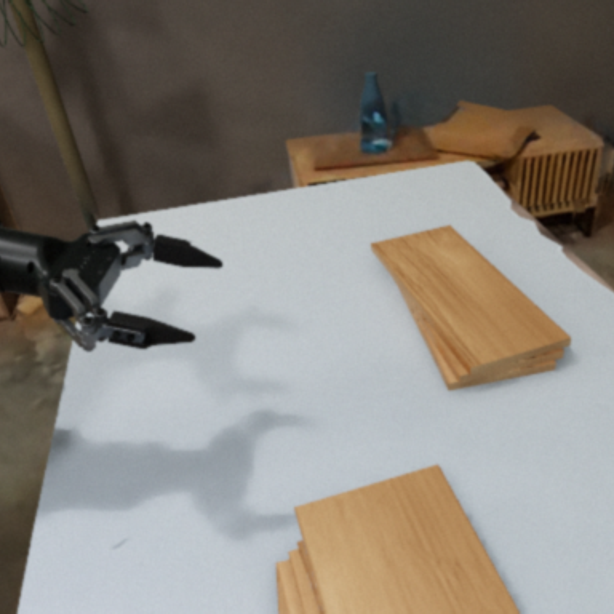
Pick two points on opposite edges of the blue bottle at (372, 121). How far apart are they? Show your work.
Physical span ≈ 29.5 cm
Opposite edges: (369, 72), (375, 154)
Span in the image = √((375 − 369)² + (154 − 72)²) = 82 px
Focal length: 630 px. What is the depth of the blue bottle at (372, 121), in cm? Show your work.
Depth = focal length × physical span ÷ span in the image = 630 × 29.5 ÷ 82 = 226.6 cm
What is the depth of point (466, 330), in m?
0.722
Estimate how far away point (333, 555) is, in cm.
46.8
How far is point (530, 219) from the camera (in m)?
1.010
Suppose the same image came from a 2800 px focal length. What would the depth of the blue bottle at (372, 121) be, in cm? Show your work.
Depth = focal length × physical span ÷ span in the image = 2800 × 29.5 ÷ 82 = 1007.3 cm
